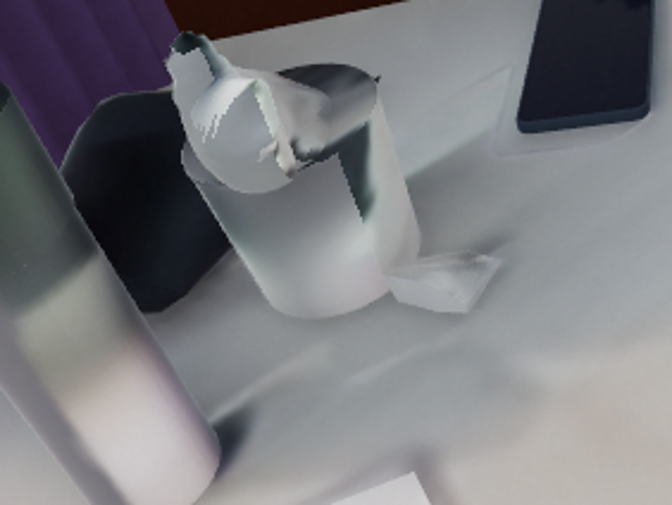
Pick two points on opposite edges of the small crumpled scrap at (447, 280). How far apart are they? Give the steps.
Actual span ≈ 5.3 cm
Opposite edges: (381, 276), (485, 283)
Span in pixels = √((485 - 381)² + (283 - 276)²) = 104 px
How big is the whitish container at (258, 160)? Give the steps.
Actual span ≈ 13.3 cm
Opposite edges: (264, 71), (334, 316)
Span in pixels = √((334 - 264)² + (316 - 71)²) = 255 px
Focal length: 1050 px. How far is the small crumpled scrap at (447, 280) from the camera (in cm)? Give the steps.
Depth = focal length × actual span / span in pixels = 1050 × 5.3 / 104 = 53.5 cm
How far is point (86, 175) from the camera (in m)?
0.581
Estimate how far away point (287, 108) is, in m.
0.499
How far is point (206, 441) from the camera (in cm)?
48.1
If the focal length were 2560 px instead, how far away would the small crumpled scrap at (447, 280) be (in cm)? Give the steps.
Depth = focal length × actual span / span in pixels = 2560 × 5.3 / 104 = 130.5 cm
